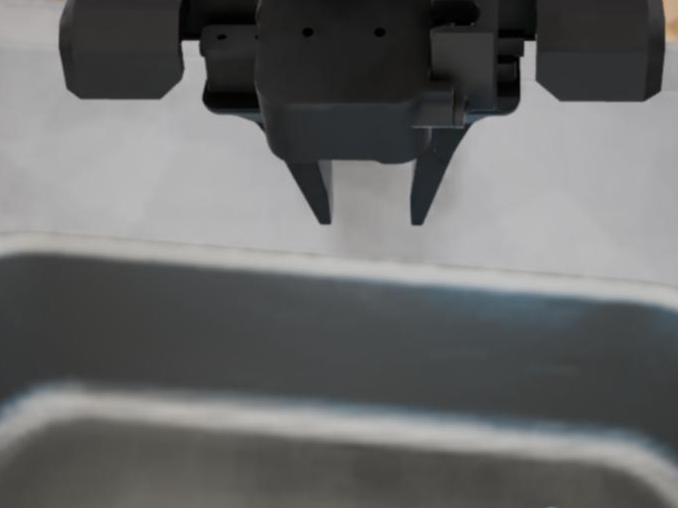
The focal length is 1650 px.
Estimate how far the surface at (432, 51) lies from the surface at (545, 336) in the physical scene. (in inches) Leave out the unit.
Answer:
12.8
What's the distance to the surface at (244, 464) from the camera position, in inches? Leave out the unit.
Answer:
32.4
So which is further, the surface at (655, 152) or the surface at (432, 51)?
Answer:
surface at (655, 152)
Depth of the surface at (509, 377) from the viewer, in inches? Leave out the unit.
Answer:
31.0
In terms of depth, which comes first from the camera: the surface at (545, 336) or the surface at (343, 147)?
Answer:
surface at (343, 147)
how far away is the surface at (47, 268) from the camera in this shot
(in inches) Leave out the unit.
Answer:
29.6
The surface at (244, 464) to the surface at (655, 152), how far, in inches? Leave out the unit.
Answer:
10.0
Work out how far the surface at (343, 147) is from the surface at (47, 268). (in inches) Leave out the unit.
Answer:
12.5
